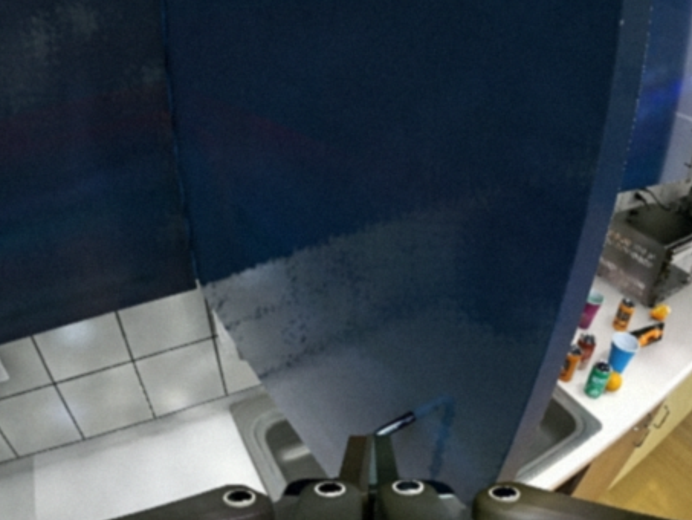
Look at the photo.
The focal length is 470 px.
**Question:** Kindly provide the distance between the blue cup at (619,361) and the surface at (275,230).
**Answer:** The estimated distance from the surface at (275,230) to the blue cup at (619,361) is 124.8 centimeters.

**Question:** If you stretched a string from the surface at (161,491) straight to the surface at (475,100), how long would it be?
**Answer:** Straight-line distance, the surface at (161,491) to the surface at (475,100): 105.0 centimeters.

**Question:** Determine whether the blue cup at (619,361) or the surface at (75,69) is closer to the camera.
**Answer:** Checking the blue cup at (619,361) against the surface at (75,69), the one with less depth is the surface at (75,69).

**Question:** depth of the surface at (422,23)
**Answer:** From where the picture was taken, the surface at (422,23) is about 13.3 centimeters away.

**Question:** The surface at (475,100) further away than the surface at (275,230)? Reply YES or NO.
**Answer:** NO

